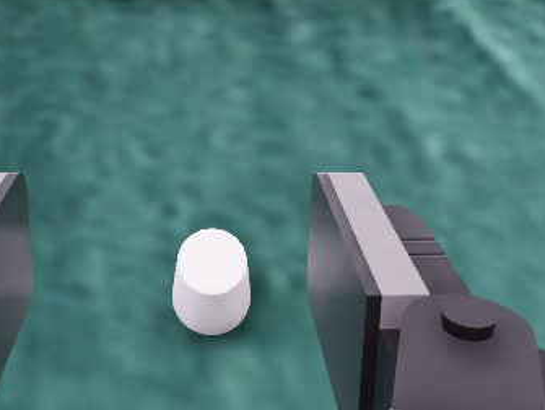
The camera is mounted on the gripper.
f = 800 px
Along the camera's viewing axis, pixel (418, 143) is 23.4 cm out.
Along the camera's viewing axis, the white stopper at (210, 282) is 18.4 cm out.
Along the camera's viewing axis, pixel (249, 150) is 22.9 cm out.
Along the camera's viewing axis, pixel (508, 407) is 6.9 cm out.
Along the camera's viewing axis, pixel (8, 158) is 22.2 cm out.
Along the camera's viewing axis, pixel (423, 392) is 7.0 cm out.
